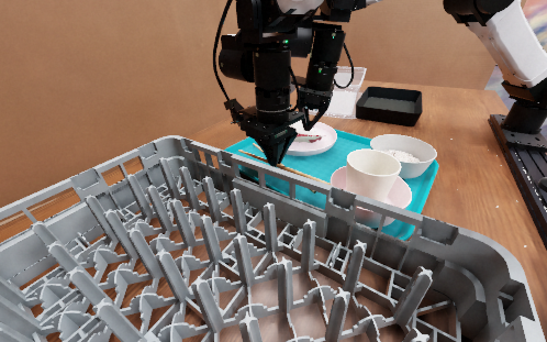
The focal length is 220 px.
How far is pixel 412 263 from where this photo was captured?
26.7cm

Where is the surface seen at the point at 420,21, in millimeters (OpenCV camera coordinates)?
(627, -643, 899)

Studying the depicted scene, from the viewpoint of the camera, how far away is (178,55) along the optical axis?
0.547 meters

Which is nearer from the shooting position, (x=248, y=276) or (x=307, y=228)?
(x=307, y=228)

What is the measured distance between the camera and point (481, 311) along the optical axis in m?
0.202

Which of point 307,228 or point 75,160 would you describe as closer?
point 307,228

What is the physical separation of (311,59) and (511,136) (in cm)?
49.4

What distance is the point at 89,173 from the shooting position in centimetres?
32.8

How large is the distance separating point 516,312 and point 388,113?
22.44 inches

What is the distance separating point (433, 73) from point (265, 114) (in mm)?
1030

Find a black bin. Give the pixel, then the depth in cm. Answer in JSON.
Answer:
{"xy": [399, 103], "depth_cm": 79.9}

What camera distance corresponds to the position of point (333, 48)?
38.8cm

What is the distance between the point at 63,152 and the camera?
0.421m

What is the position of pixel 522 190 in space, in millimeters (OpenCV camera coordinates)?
(444, 33, 390)

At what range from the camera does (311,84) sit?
434 millimetres

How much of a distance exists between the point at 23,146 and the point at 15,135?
0.021 metres

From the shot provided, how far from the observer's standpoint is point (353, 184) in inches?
13.19

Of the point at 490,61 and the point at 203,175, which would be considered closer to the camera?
the point at 203,175
